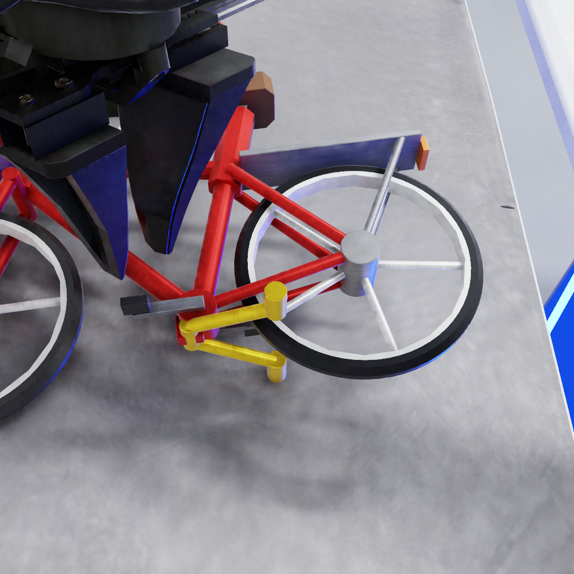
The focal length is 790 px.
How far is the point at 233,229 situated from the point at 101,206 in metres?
0.135

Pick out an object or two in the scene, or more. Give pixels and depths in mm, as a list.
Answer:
- wheel [21, 398]: 287 mm
- bike [404, 148]: 344 mm

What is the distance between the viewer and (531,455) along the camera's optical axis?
0.328 m

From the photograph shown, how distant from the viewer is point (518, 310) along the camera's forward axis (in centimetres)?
38.1

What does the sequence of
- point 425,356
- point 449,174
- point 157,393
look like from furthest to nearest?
point 449,174 → point 157,393 → point 425,356

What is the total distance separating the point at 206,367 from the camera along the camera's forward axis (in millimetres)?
329

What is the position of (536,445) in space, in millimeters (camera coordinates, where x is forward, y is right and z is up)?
(332, 105, -67)

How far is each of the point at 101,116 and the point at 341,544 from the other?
172 millimetres

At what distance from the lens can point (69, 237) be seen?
36.4cm

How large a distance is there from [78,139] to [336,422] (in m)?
0.156

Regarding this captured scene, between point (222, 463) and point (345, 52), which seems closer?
point (222, 463)

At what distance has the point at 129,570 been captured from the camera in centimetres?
27.0

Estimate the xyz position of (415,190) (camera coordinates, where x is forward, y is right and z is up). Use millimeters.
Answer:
(333, 54, 41)

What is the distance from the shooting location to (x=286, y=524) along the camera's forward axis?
290mm

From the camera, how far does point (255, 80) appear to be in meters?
0.352

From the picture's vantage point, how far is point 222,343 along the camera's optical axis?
0.310 metres

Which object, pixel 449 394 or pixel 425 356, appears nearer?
pixel 425 356

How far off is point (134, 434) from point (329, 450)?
0.252 feet
